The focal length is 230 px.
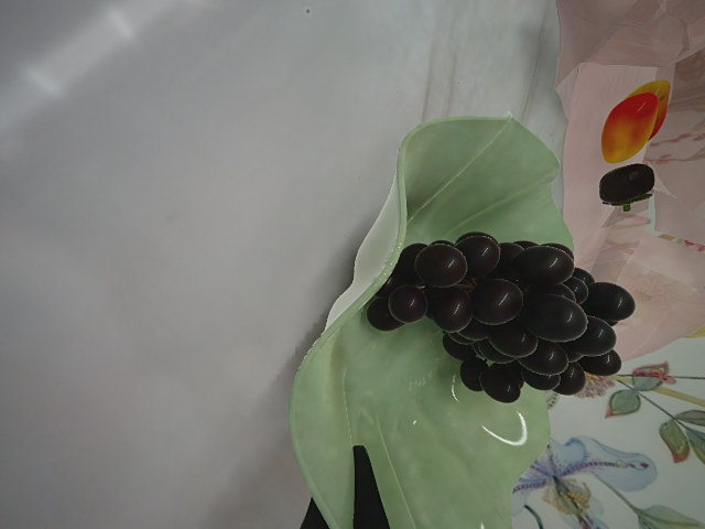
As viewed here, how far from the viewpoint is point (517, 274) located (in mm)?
98

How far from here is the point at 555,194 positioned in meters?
0.285

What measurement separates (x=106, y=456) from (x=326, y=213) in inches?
5.47

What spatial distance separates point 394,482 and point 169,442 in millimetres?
108

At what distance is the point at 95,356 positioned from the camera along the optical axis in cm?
8.5

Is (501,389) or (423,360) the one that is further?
(423,360)

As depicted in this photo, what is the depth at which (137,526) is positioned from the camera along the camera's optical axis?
0.103 meters

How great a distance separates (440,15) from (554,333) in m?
0.188

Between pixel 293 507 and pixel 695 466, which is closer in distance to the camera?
pixel 293 507

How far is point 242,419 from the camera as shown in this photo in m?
0.120

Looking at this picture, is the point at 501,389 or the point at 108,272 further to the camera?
the point at 501,389

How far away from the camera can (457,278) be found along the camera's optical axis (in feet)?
0.296

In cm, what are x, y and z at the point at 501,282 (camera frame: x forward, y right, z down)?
(9.5, 6.2, 0.8)

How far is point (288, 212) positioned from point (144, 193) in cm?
5.3

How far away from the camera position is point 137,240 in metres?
0.086

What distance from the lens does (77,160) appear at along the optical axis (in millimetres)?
74

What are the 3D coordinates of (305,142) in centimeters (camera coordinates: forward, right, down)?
(11.2, -2.3, -5.9)
